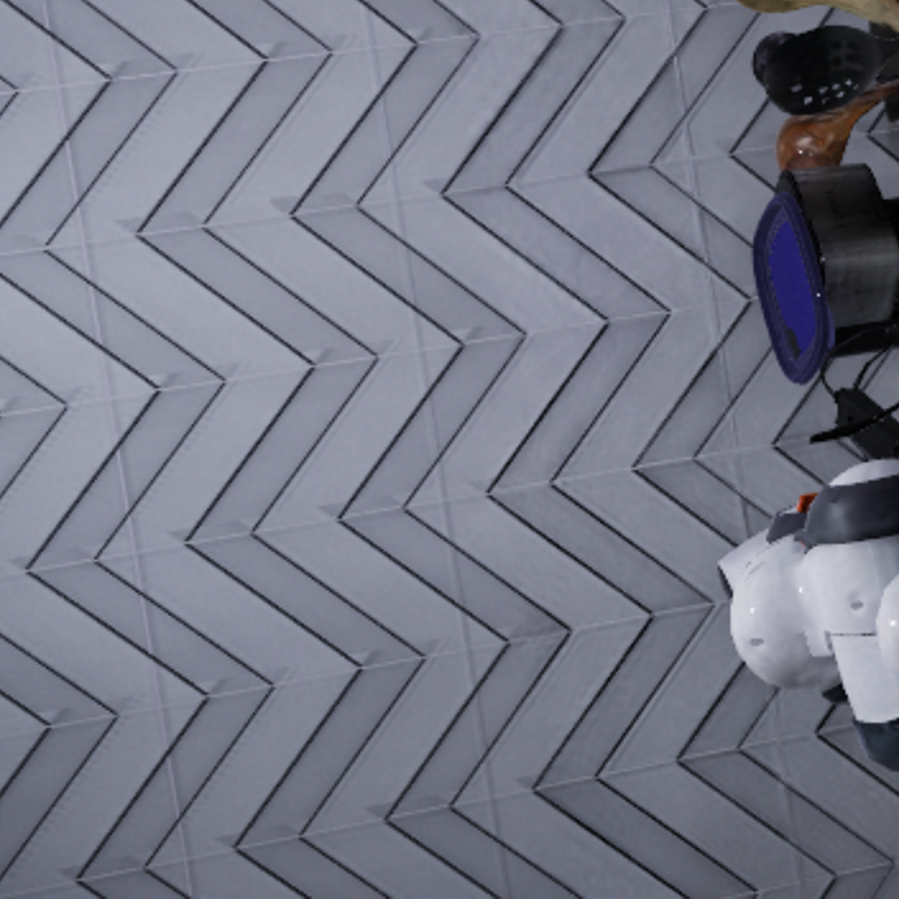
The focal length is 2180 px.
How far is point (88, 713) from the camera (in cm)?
206.6
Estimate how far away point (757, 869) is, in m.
2.217
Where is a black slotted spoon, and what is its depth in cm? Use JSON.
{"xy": [833, 62], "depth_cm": 178.1}
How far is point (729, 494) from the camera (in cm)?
220.9
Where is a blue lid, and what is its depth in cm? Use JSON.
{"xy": [782, 302], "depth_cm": 211.9}
